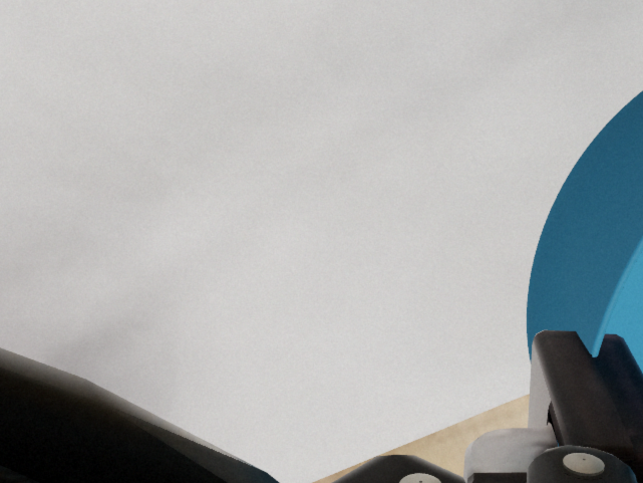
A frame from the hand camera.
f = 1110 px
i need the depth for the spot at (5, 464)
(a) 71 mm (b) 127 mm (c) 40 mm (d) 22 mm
(c) 40 mm
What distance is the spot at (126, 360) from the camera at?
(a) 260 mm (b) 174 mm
(a) 260 mm
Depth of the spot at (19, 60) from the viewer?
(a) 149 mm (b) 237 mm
(b) 237 mm
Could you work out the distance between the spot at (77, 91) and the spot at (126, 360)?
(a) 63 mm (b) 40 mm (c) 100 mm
(a) 63 mm
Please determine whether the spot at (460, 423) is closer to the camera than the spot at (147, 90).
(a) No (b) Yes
(a) No
